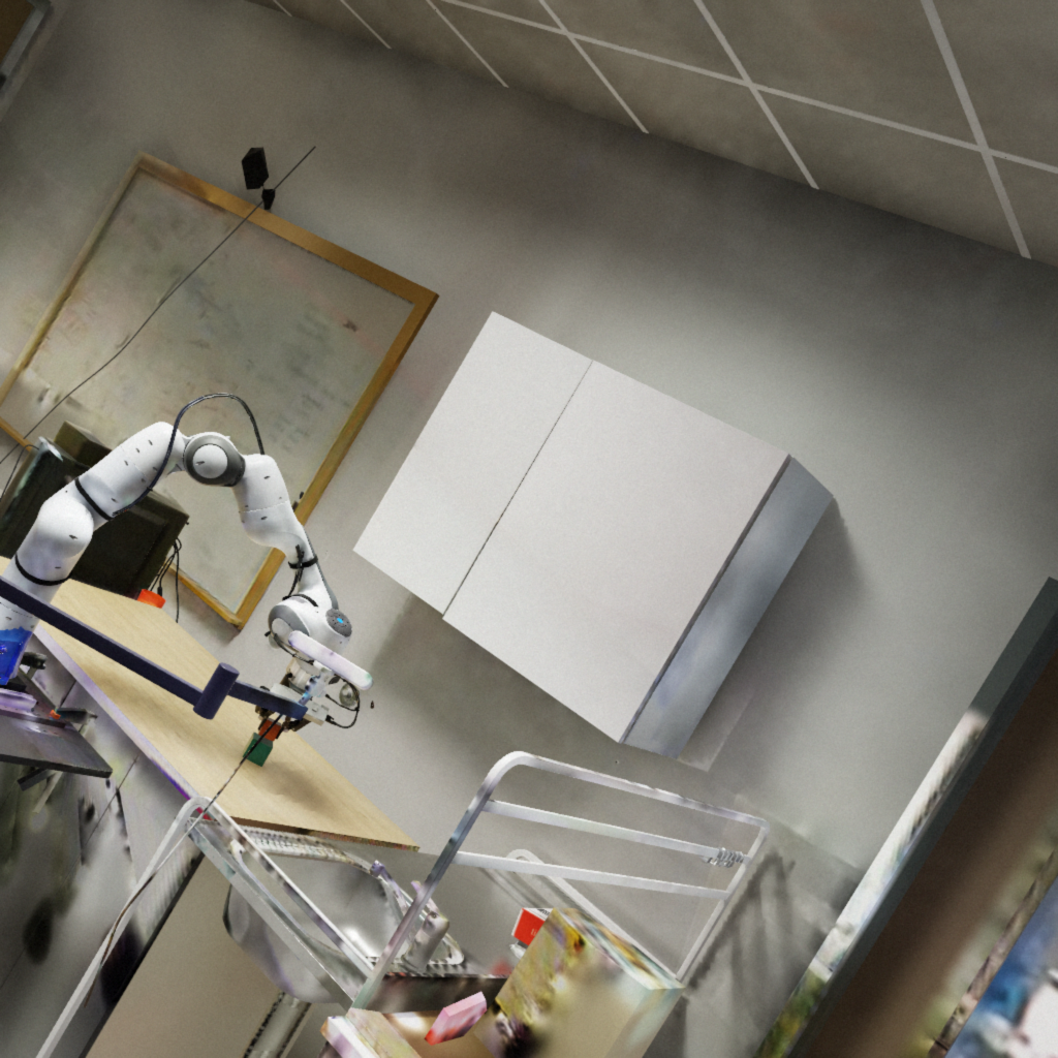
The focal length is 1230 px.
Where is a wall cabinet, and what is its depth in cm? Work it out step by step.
Location: (559, 559)
Opposite edges: (531, 680), (692, 407)
Span in the image = √((692 − 531)² + (680 − 407)²) = 317 px
Actual span ≈ 75.6 cm
Depth = focal length × actual span ÷ span in the image = 1230 × 75.6 ÷ 317 = 293.3 cm
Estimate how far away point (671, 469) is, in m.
2.898
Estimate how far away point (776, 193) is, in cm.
334.1
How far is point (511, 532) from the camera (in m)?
3.086
